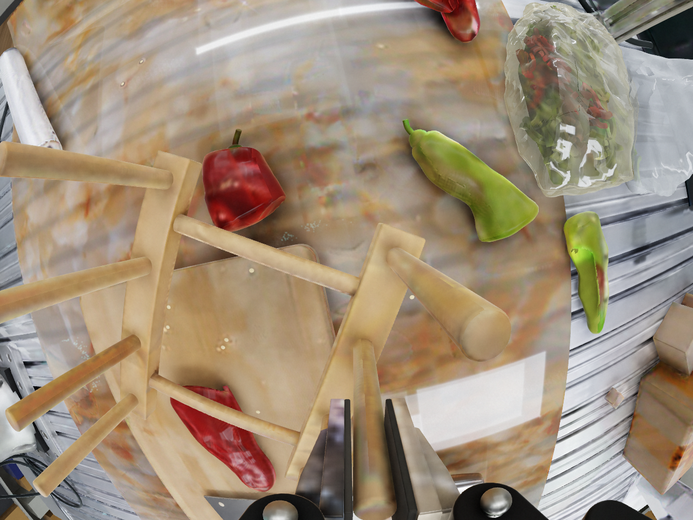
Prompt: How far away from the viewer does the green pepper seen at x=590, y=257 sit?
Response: Roughly 7.5 in from the viewpoint.

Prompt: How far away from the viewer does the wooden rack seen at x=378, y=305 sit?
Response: Roughly 5.2 in from the viewpoint.

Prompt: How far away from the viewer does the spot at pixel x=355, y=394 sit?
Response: Roughly 3.6 in from the viewpoint.

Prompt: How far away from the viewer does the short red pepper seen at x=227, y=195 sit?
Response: Roughly 6.8 in from the viewpoint.

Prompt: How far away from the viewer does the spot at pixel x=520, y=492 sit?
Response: Roughly 10.0 in from the viewpoint.

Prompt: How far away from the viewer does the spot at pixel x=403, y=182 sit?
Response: Roughly 8.3 in from the viewpoint.

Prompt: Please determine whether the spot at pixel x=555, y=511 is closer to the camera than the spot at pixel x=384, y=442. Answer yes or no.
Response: no

